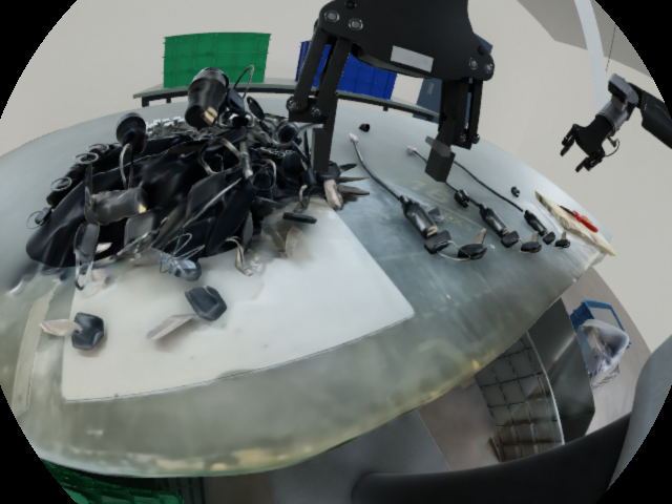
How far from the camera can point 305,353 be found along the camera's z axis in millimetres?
120

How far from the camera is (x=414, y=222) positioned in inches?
8.83

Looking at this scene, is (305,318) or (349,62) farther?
(349,62)

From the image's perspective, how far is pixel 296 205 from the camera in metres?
0.212

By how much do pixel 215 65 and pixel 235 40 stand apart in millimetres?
186

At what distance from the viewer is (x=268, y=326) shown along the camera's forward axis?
0.127 meters

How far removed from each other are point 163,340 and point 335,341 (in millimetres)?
94

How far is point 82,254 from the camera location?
4.00 inches

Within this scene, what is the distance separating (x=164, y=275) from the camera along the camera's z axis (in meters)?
0.134

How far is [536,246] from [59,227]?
18.86 inches

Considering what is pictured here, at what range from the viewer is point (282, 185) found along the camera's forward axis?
0.789 ft

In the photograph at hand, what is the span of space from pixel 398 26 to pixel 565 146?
0.482 meters

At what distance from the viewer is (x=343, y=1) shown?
0.063m

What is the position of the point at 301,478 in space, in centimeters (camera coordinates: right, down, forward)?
(-8.5, 56.1, 43.3)

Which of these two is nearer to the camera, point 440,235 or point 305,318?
point 305,318

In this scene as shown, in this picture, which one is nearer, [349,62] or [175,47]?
[175,47]

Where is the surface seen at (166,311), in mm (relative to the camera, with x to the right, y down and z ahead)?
(-97, 34, 117)
